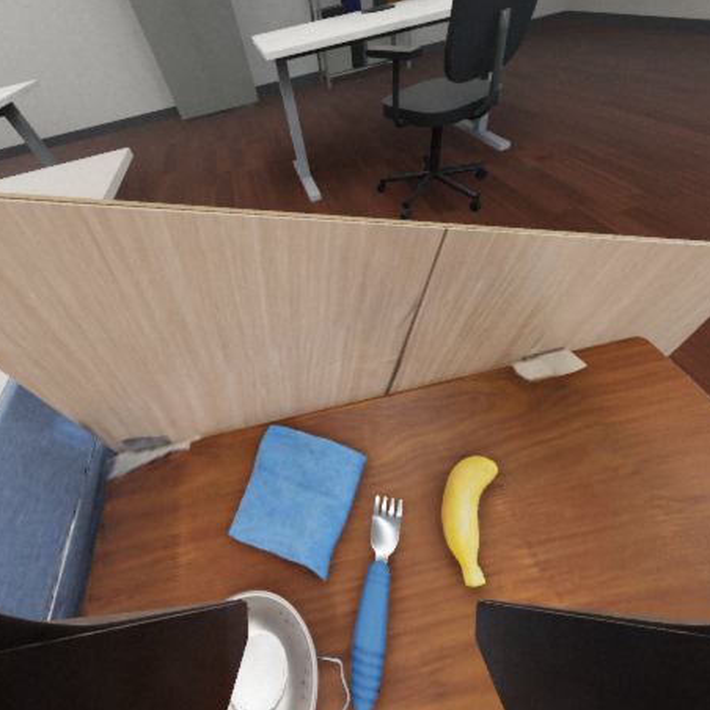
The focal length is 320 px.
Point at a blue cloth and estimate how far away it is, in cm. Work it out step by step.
Location: (294, 516)
Endpoints: (248, 482), (346, 517)
Apparent size = √((346 − 248)² + (517 − 482)²) = 104 px
Real size ≈ 10.5 cm
Depth = focal length × real size / apparent size = 320 × 10.5 / 104 = 32.3 cm
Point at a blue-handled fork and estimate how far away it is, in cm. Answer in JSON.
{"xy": [363, 682], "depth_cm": 22.2}
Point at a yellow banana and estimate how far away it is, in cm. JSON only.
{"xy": [468, 492], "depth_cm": 27.3}
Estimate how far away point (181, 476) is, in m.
0.35
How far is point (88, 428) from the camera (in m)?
0.33
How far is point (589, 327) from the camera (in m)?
0.36
